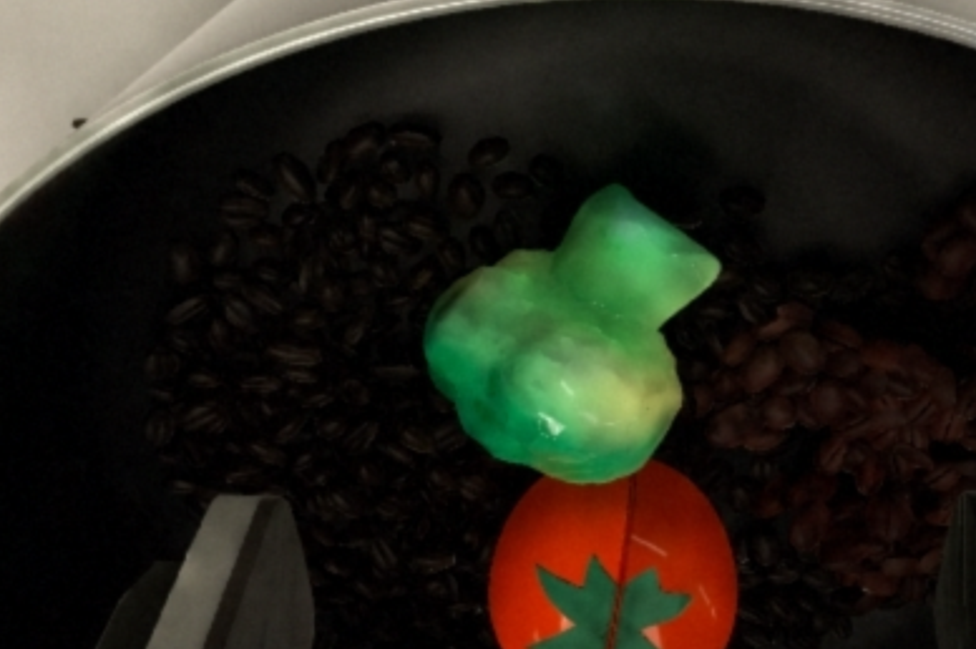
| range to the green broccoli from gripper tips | 3 inches. |
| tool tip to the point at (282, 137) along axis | 5 inches. |
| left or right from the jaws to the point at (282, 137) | Left. |
